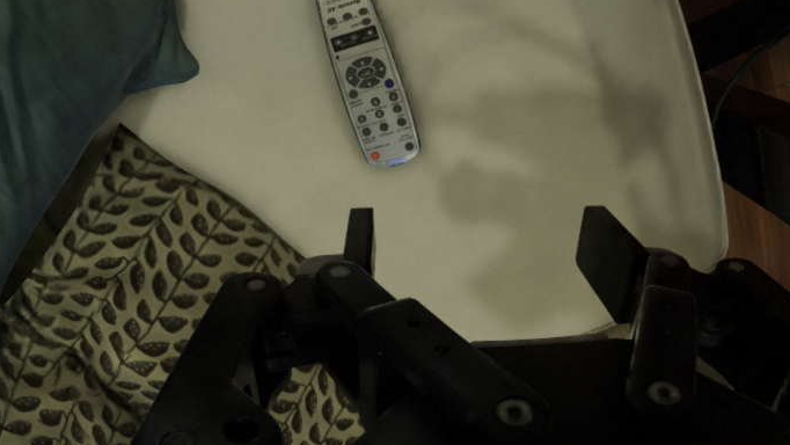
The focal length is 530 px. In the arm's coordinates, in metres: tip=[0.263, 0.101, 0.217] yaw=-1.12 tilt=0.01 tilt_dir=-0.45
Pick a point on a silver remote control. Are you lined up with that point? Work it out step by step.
Silver remote control: pixel (388, 137)
Spot straight below the gripper: (416, 91)
Error right in the image ≈ -0.023 m
Error up in the image ≈ -0.033 m
Image right, in the arm's axes = (cos(yaw), sin(yaw)) = (cos(-1.12), sin(-1.12)) = (0.436, -0.900)
Image up, in the arm's axes = (-sin(yaw), cos(yaw)) = (0.900, 0.436)
Move = error right × image right + error up × image up = -0.023 × (0.436, -0.900) + (-0.033) × (0.900, 0.436) = (-0.040, 0.006) m
Target = tip + move = (0.263, 0.101) + (-0.040, 0.006) = (0.223, 0.107) m
Distance to move = √((-0.040)² + 0.006²) = 0.040 m
Lined up (within 0.02 m)? 0.040 ≥ 0.02, so no
